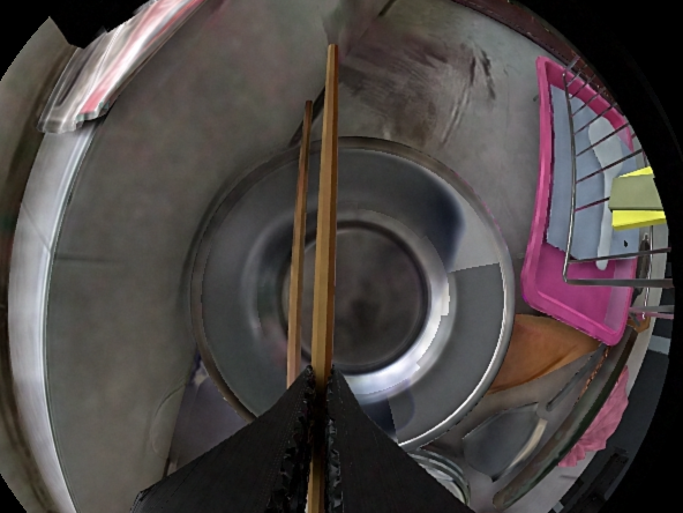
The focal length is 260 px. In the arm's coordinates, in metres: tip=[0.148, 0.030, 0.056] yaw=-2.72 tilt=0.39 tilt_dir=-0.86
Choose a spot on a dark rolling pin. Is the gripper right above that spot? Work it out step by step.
Dark rolling pin: at (570, 428)
Where the gripper would land: (343, 326)
Offset right in the image ~ 0.239 m
Offset up in the image ~ -0.102 m
Image right, in the arm's axes = (cos(yaw), sin(yaw)) = (cos(-2.72), sin(-2.72)) = (-0.912, -0.409)
Image up, in the arm's axes = (-sin(yaw), cos(yaw)) = (0.409, -0.912)
Move = offset right * image right + offset up * image up = 0.239 * (-0.912, -0.409) + (-0.102) * (0.409, -0.912) = (-0.260, -0.005) m
Goal = tip + move = (0.148, 0.030) + (-0.260, -0.005) = (-0.112, 0.025) m
Distance to move = sqrt((-0.260)**2 + (-0.005)**2) = 0.260 m
Lined up (within 0.02 m)? 0.260 >= 0.02, so no
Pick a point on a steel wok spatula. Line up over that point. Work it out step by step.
Steel wok spatula: at (507, 450)
Where the gripper would land: (343, 326)
Offset right in the image ~ 0.176 m
Offset up in the image ~ -0.128 m
Image right, in the arm's axes = (cos(yaw), sin(yaw)) = (cos(-2.72), sin(-2.72)) = (-0.912, -0.409)
Image up, in the arm's axes = (-sin(yaw), cos(yaw)) = (0.409, -0.912)
Move = offset right * image right + offset up * image up = 0.176 * (-0.912, -0.409) + (-0.128) * (0.409, -0.912) = (-0.213, 0.045) m
Goal = tip + move = (0.148, 0.030) + (-0.213, 0.045) = (-0.065, 0.075) m
Distance to move = sqrt((-0.213)**2 + 0.045**2) = 0.218 m
Lined up already (within 0.02 m)? 0.218 >= 0.02, so no
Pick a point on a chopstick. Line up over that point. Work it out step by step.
Chopstick: at (297, 251)
Where the gripper would land: (343, 326)
Offset right in the image ~ -0.021 m
Offset up in the image ~ 0.052 m
Image right, in the arm's axes = (cos(yaw), sin(yaw)) = (cos(-2.72), sin(-2.72)) = (-0.912, -0.409)
Image up, in the arm's axes = (-sin(yaw), cos(yaw)) = (0.409, -0.912)
Move = offset right * image right + offset up * image up = -0.021 * (-0.912, -0.409) + 0.052 * (0.409, -0.912) = (0.040, -0.039) m
Goal = tip + move = (0.148, 0.030) + (0.040, -0.039) = (0.188, -0.009) m
Distance to move = sqrt(0.040**2 + (-0.039)**2) = 0.056 m
Lined up already (within 0.02 m)? 0.056 >= 0.02, so no
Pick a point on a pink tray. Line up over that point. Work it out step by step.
Pink tray: at (540, 262)
Where the gripper would land: (343, 326)
Offset right in the image ~ 0.163 m
Offset up in the image ~ 0.056 m
Image right, in the arm's axes = (cos(yaw), sin(yaw)) = (cos(-2.72), sin(-2.72)) = (-0.912, -0.409)
Image up, in the arm's axes = (-sin(yaw), cos(yaw)) = (0.409, -0.912)
Move = offset right * image right + offset up * image up = 0.163 * (-0.912, -0.409) + 0.056 * (0.409, -0.912) = (-0.126, -0.118) m
Goal = tip + move = (0.148, 0.030) + (-0.126, -0.118) = (0.022, -0.088) m
Distance to move = sqrt((-0.126)**2 + (-0.118)**2) = 0.173 m
Lined up already (within 0.02 m)? 0.173 >= 0.02, so no
